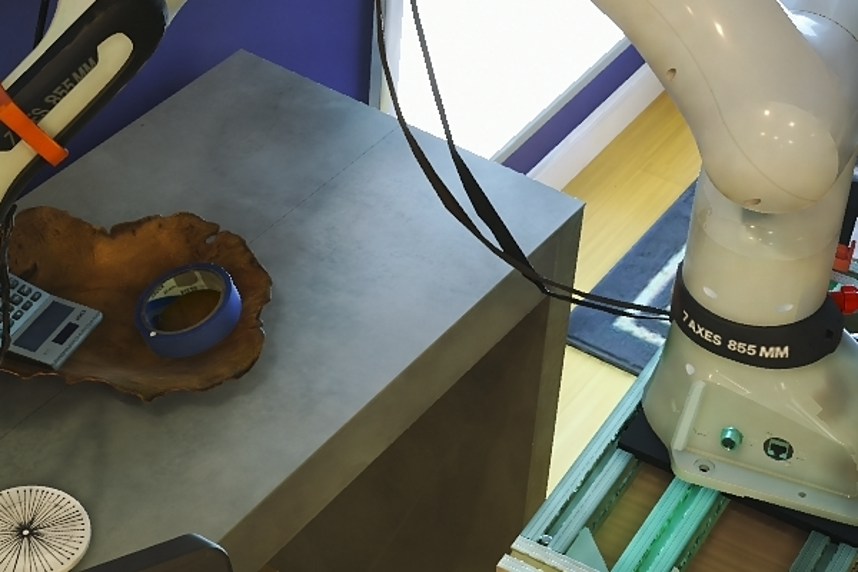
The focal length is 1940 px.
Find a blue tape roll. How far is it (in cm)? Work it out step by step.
Location: (215, 321)
Endpoints: (140, 334), (234, 287)
Size in the image = sqrt((234 - 140)^2 + (334 - 287)^2) = 105 px
True size: about 9.3 cm
Distance = focal length * true size / size in the image = 1940 * 9.3 / 105 = 171.8 cm
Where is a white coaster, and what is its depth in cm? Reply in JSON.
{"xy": [43, 521], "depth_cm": 157.8}
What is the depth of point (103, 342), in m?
1.75
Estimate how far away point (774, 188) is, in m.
1.31
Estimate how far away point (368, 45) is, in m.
2.46
